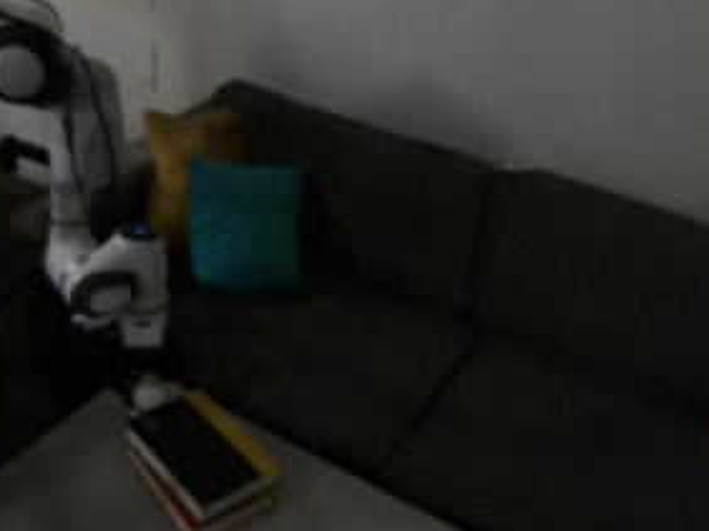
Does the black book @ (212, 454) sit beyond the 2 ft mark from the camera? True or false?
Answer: True
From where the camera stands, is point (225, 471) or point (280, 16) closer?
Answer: Point (225, 471)
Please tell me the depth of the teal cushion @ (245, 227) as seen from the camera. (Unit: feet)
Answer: 6.4 ft
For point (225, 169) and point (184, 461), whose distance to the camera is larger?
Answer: Point (225, 169)
